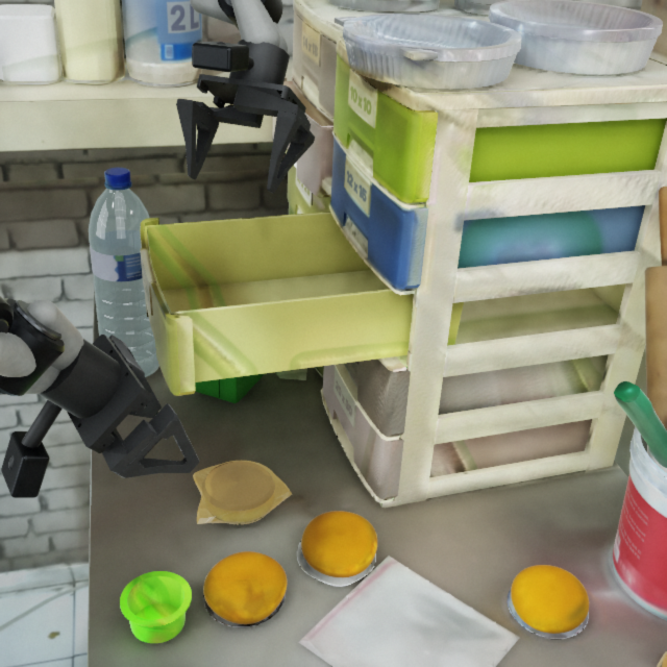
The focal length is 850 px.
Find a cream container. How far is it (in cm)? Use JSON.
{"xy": [82, 50], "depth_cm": 124.5}
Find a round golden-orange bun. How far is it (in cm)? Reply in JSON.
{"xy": [247, 594], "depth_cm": 85.9}
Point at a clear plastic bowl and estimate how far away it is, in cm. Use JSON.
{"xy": [412, 64], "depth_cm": 77.1}
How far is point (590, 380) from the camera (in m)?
1.053
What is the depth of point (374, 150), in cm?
87.4
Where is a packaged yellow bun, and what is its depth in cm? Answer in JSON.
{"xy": [235, 495], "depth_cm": 98.4}
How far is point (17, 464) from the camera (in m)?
0.693
